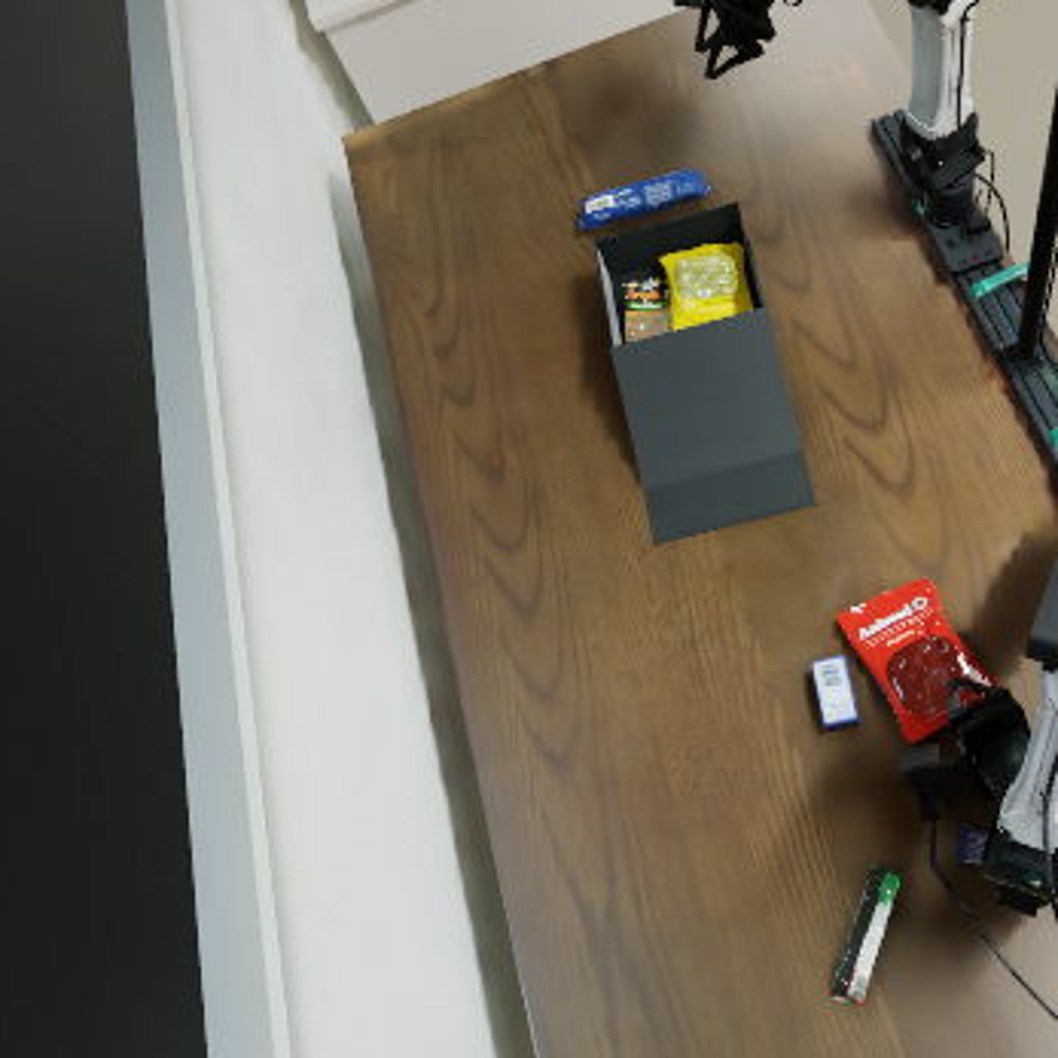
Between the blue wrapped bar near column 654, row 202 and the mint box near column 827, row 699, the one more in the foreground is the mint box.
For the dark box near column 708, row 449, the width is twenty centimetres.
The wrapped bar near column 861, row 968 sits one hundred sixteen centimetres from the camera.
